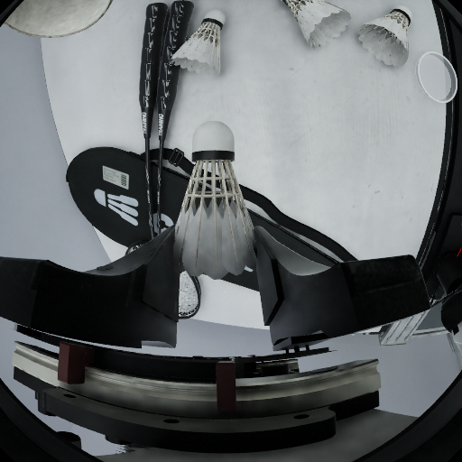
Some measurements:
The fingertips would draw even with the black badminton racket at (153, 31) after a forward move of 24.4 centimeters.
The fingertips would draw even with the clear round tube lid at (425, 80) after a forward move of 15.3 centimeters.
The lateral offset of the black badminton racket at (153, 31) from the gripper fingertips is 8.3 centimeters left.
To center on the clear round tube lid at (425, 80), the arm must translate right.
